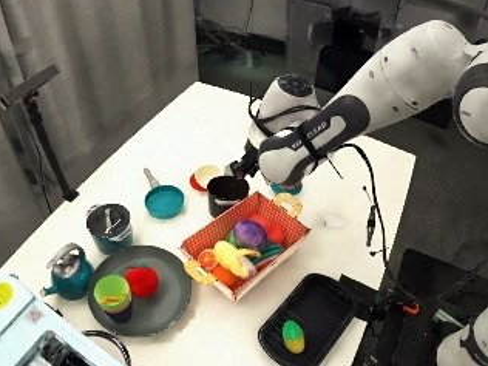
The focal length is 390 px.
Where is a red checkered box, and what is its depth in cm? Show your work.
Location: (288, 220)
Endpoints: (223, 213), (271, 270)
Size in pixels = √((271 - 223)² + (270 - 213)²) = 75 px
True size ≈ 18.5 cm
Depth = focal length × true size / size in pixels = 390 × 18.5 / 75 = 96.2 cm
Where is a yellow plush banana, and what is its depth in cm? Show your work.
Location: (238, 260)
Endpoints: (214, 254), (254, 266)
Size in pixels = √((254 - 214)² + (266 - 254)²) = 42 px
True size ≈ 9.6 cm
Depth = focal length × true size / size in pixels = 390 × 9.6 / 42 = 89.1 cm
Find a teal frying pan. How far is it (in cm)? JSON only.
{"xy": [159, 204], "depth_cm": 110.8}
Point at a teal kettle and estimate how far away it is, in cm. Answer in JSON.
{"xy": [77, 289], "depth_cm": 88.9}
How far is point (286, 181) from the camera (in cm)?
68.0
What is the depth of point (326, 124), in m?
0.557
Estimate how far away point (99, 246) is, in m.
0.971
